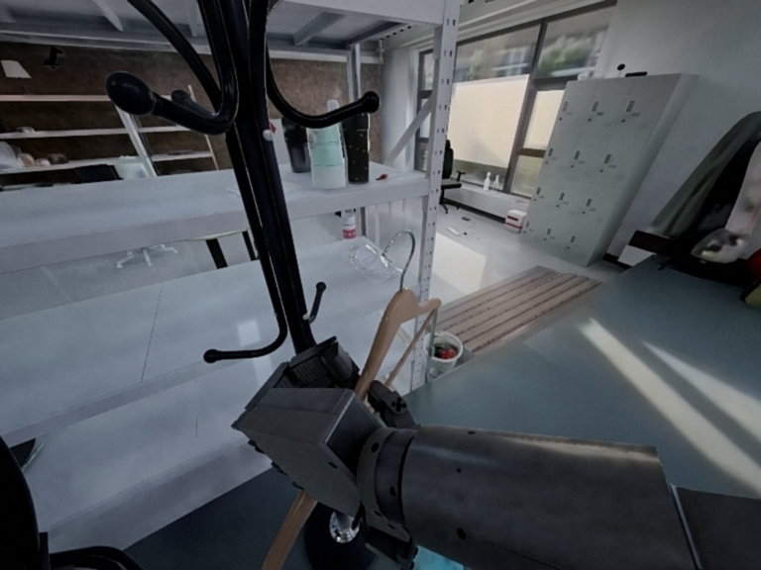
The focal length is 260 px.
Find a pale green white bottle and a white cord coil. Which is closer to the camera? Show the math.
Pale green white bottle: pixel (324, 164), depth ≈ 73.9 cm
White cord coil: pixel (373, 260), depth ≈ 123.2 cm
Depths: 73.9 < 123.2
Closer to the camera: pale green white bottle
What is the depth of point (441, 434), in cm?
12.4
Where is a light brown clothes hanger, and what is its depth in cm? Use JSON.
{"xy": [401, 299], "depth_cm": 28.6}
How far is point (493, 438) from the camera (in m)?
0.11
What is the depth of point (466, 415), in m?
1.42
